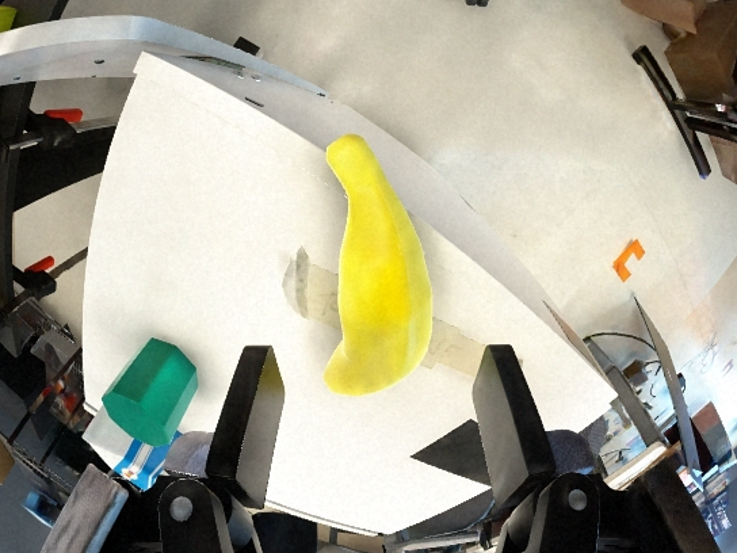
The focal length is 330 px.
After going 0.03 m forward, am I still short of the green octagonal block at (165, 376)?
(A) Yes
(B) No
B
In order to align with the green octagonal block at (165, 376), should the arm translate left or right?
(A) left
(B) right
A
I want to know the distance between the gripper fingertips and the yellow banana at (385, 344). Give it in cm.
1.0 cm.
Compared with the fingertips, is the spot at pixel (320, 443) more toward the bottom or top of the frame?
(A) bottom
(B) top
A
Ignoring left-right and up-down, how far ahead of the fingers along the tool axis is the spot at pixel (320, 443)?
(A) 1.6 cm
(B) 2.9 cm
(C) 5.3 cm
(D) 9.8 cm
B
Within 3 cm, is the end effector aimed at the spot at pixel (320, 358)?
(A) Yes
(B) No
B
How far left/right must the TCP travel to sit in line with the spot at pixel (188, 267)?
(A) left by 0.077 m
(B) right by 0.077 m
A
